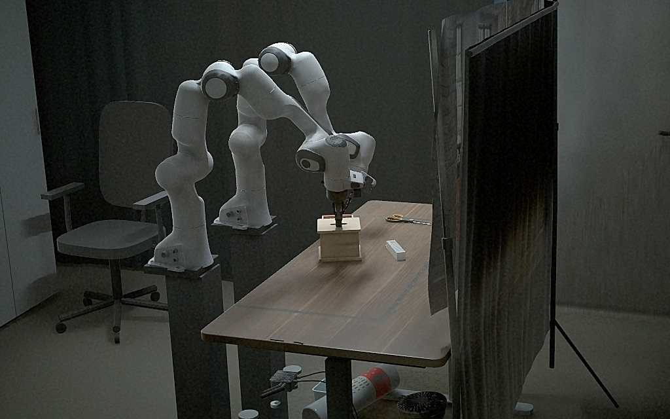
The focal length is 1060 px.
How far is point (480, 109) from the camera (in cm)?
293.2
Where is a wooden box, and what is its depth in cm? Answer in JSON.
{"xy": [349, 242], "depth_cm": 365.3}
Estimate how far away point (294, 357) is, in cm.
503.8
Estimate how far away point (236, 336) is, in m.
3.05
